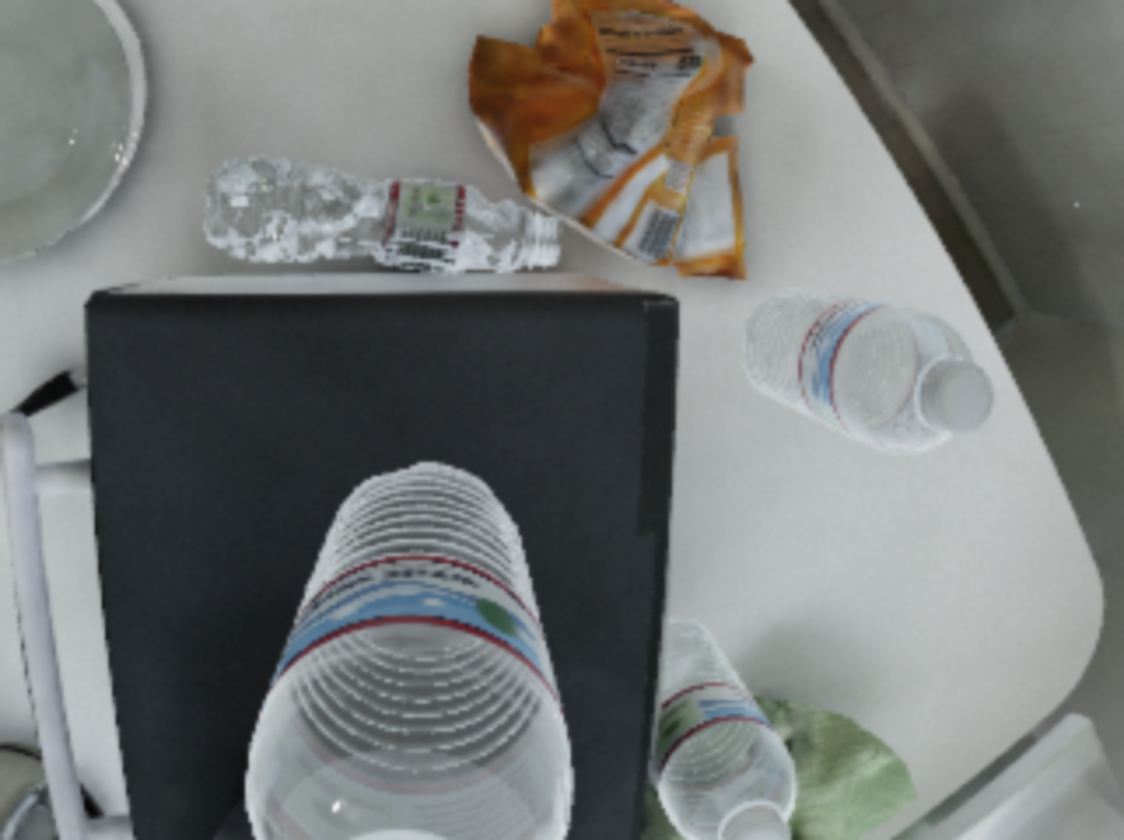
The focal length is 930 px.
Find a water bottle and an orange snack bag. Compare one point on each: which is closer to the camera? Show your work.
Water bottle: at (856, 355), depth ≈ 35.4 cm
Orange snack bag: at (590, 99), depth ≈ 42.9 cm
Comparison: 35.4 < 42.9
Closer: water bottle
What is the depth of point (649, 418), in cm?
30.2
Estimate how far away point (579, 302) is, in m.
0.301
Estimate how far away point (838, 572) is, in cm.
52.1
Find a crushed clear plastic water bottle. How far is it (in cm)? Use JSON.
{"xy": [299, 197], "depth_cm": 44.6}
